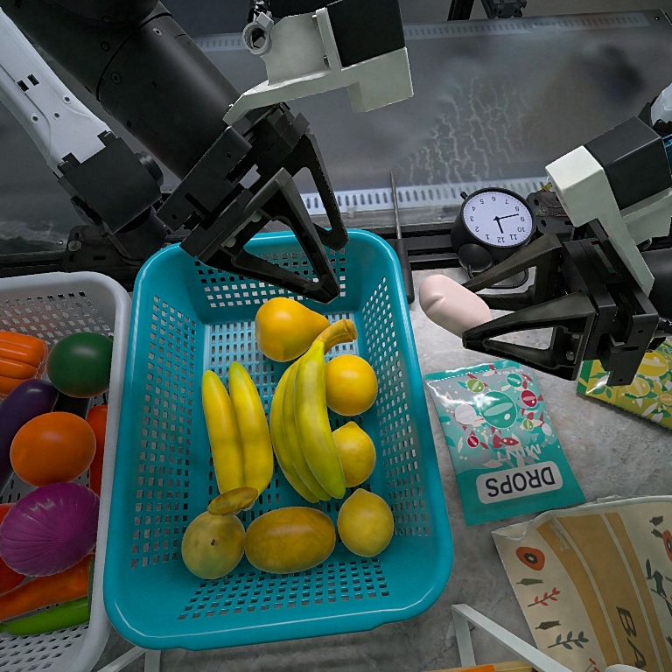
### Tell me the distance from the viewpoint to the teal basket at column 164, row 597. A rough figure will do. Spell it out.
thirty-four centimetres

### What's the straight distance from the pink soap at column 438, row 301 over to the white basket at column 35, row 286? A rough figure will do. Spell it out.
thirty-nine centimetres

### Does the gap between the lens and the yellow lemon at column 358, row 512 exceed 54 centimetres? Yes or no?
no

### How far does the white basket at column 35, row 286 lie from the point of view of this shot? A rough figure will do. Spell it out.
forty-one centimetres

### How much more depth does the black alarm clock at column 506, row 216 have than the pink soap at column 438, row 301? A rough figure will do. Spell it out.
twenty-five centimetres

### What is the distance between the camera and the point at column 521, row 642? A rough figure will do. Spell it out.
twenty-seven centimetres

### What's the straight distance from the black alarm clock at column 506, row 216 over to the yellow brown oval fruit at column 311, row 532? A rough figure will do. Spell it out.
forty-three centimetres

